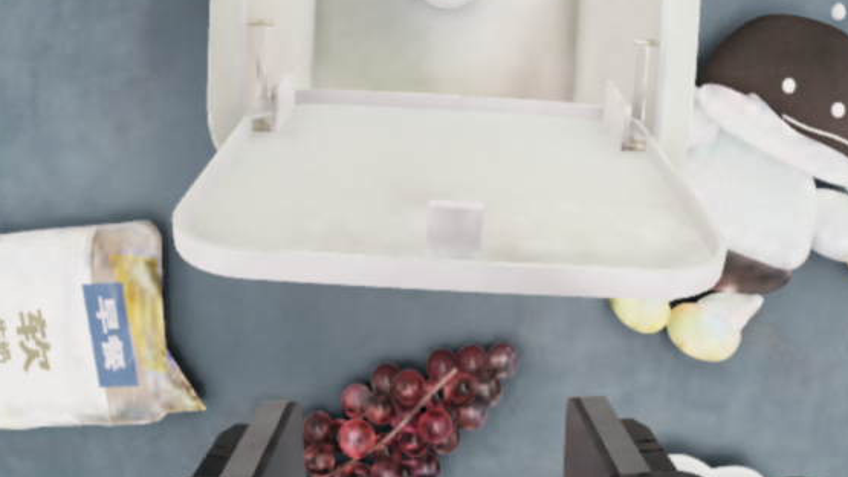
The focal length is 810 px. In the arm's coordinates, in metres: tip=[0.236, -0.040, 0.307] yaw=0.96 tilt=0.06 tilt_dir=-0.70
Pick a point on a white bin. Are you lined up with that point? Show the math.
White bin: pixel (521, 118)
Going straight down, the gripper lands at: (432, 206)
Error right in the picture ≈ 0.028 m
Error up in the picture ≈ 0.054 m
Picture right, in the arm's axes = (cos(yaw), sin(yaw)) = (cos(0.96), sin(0.96)) = (0.574, 0.819)
Picture up, in the arm's axes = (-sin(yaw), cos(yaw)) = (-0.819, 0.574)
Move = error right * picture right + error up * picture up = 0.028 * (0.574, 0.819) + 0.054 * (-0.819, 0.574) = (-0.028, 0.054) m
New position = tip + move = (0.236, -0.040) + (-0.028, 0.054) = (0.208, 0.014) m
Distance to move = sqrt((-0.028)^2 + 0.054^2) = 0.061 m
Lined up (within 0.02 m)? 0.061 >= 0.02, so no
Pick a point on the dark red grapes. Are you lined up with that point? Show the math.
Dark red grapes: pixel (451, 398)
Going straight down, the gripper lands at: (432, 206)
Error right in the picture ≈ 0.009 m
Error up in the picture ≈ -0.093 m
Picture right, in the arm's axes = (cos(yaw), sin(yaw)) = (cos(0.96), sin(0.96)) = (0.574, 0.819)
Picture up, in the arm's axes = (-sin(yaw), cos(yaw)) = (-0.819, 0.574)
Move = error right * picture right + error up * picture up = 0.009 * (0.574, 0.819) + (-0.093) * (-0.819, 0.574) = (0.081, -0.046) m
New position = tip + move = (0.236, -0.040) + (0.081, -0.046) = (0.317, -0.086) m
Distance to move = sqrt(0.081^2 + (-0.046)^2) = 0.093 m
Lined up (within 0.02 m)? 0.093 >= 0.02, so no
